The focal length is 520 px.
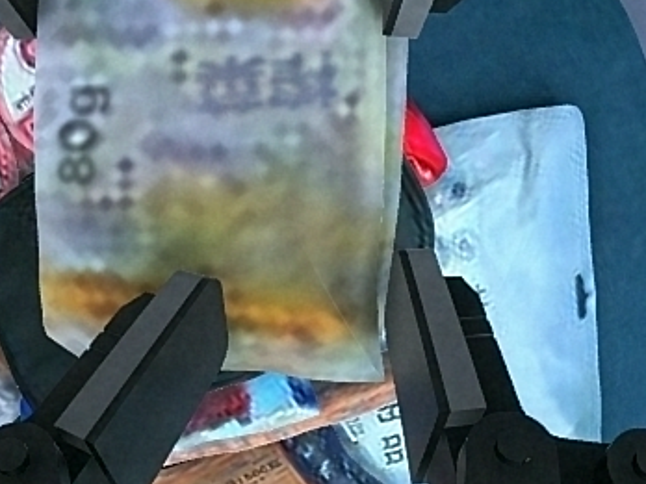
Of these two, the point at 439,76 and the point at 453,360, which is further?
the point at 439,76

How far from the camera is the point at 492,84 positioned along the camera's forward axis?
275 millimetres

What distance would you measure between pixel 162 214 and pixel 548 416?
11.28 inches

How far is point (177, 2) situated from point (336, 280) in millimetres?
56

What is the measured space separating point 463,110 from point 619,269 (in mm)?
148

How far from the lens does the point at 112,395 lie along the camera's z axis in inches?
2.52

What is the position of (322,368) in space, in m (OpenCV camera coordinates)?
(0.000, 0.026, 0.104)

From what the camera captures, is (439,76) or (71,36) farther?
(439,76)

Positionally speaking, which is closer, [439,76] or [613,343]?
[439,76]

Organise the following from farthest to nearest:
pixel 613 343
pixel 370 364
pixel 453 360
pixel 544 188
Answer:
pixel 613 343 > pixel 544 188 > pixel 370 364 > pixel 453 360

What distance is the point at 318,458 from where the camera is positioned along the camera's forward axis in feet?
0.946

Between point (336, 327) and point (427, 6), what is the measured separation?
6.0 centimetres

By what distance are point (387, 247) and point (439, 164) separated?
16.8 cm

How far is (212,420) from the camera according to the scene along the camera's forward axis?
251mm

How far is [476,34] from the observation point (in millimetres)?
269

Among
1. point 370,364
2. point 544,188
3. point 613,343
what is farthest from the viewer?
point 613,343

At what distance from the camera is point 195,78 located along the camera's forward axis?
8.1 centimetres

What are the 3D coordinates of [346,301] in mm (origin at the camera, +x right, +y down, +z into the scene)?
(4, 11, 97)

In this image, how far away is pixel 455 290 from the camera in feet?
0.292

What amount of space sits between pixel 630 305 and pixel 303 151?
0.306 meters

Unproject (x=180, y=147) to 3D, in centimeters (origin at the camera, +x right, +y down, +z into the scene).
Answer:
(-2.4, -1.6, 8.4)

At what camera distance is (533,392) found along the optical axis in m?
0.287

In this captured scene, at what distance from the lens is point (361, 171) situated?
0.300 feet
